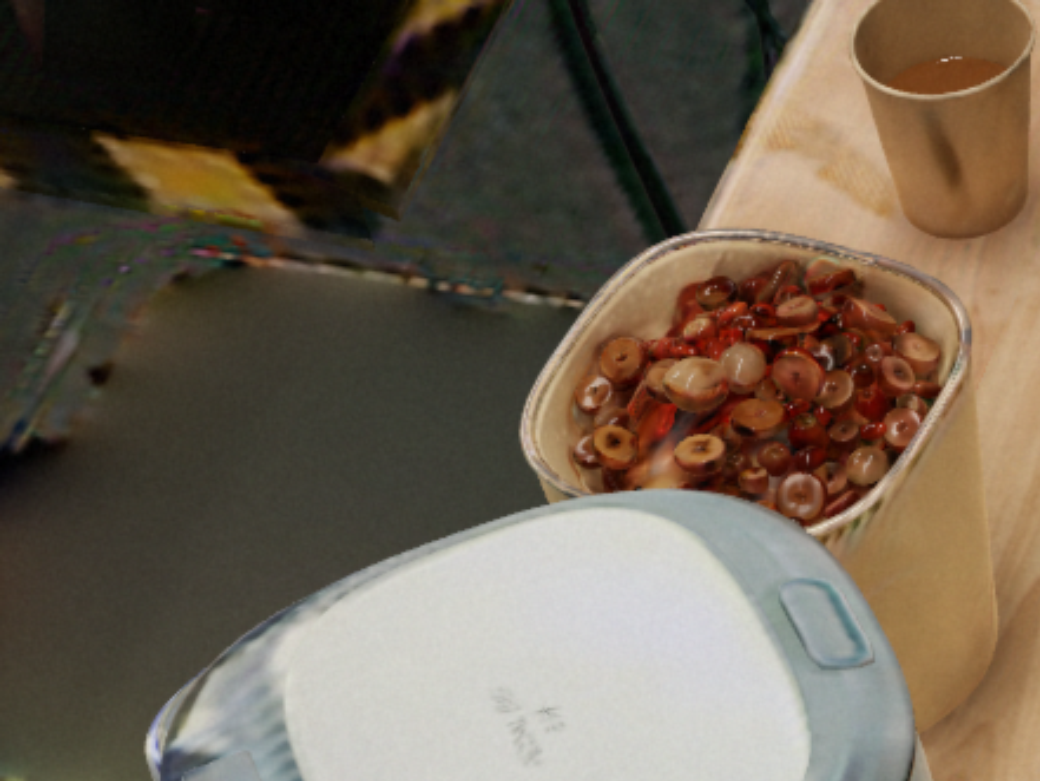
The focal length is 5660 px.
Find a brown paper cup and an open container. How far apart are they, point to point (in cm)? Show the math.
Brown paper cup: at (951, 123), depth ≈ 215.6 cm
Open container: at (654, 317), depth ≈ 203.0 cm
Offset in the image plane ≈ 13.0 cm
Depth offset = 215.6 − 203.0 = 12.6 cm
Distance = √(offset in the image plane² + depth offset²) = √(13.0² + 12.6²) = 18.1 cm
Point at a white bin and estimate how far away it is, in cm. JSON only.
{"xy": [326, 775], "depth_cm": 169.6}
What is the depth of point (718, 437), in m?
1.968
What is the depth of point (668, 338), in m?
2.003
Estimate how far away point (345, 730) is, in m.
1.708
